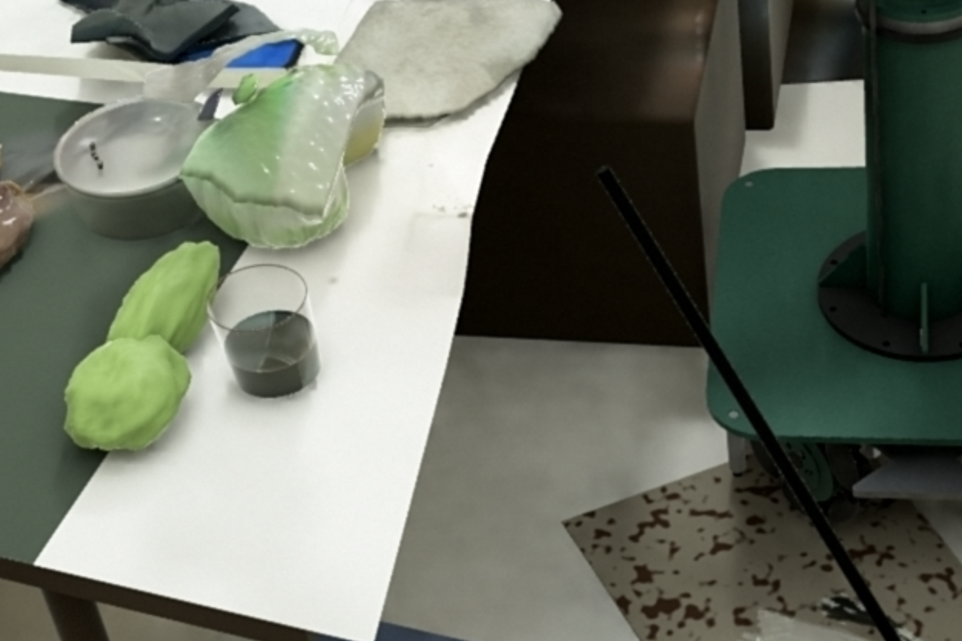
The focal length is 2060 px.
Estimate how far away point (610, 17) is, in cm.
281.3
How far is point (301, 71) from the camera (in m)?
1.931
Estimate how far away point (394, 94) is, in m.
2.028
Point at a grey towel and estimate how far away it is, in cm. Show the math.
Pixel: (443, 33)
Edges: (333, 61), (530, 61)
Span in the image = 530 - 333 = 197 px
Physical span ≈ 20.2 cm
Distance = focal length · physical span / span in the image = 2060 · 20.2 / 197 = 211.2 cm
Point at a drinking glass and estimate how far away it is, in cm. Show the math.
Pixel: (275, 334)
Edges: (249, 266), (277, 397)
Span in the image = √((277 - 249)² + (397 - 266)²) = 134 px
Physical span ≈ 11.4 cm
Distance = focal length · physical span / span in the image = 2060 · 11.4 / 134 = 175.3 cm
